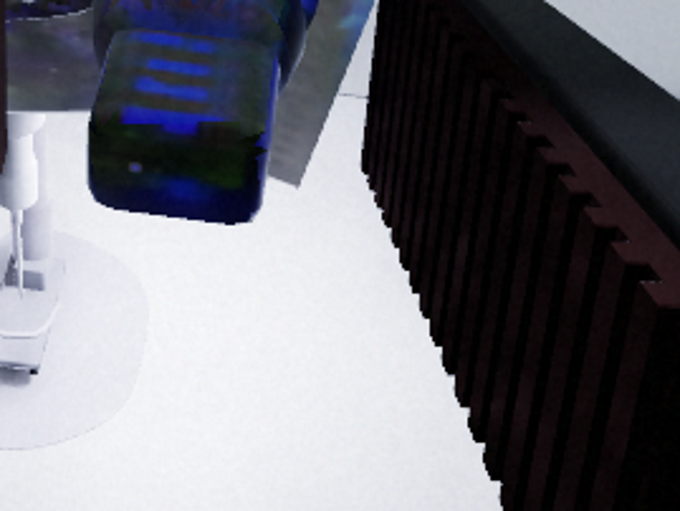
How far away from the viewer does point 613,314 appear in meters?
0.064

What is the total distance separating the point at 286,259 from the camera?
11.50 inches

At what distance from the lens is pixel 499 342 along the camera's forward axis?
83mm

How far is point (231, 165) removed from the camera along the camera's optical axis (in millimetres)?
118

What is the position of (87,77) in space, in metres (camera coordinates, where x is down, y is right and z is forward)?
(-0.027, -0.038, 0.189)

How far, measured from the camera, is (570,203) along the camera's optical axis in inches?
2.77

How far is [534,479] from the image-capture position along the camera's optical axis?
75 millimetres

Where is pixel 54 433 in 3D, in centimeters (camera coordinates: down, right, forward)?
(3.6, -5.6, 25.1)

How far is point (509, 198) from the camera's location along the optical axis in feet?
0.264

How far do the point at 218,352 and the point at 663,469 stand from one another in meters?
0.213

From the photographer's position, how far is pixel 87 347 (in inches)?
10.49

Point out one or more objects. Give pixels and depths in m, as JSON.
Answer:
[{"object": "dark stepped cylinder", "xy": [203, 102], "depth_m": 0.116}]
